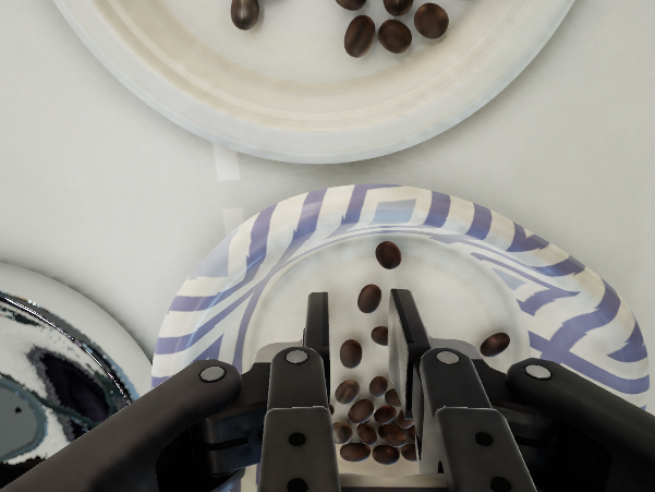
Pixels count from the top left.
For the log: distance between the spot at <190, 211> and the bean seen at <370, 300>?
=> 6.9 cm
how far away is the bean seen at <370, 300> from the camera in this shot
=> 15.5 cm
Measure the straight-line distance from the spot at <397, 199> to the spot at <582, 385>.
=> 5.7 cm
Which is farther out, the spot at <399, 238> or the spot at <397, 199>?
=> The spot at <399, 238>
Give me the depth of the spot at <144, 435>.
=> 7.9 cm
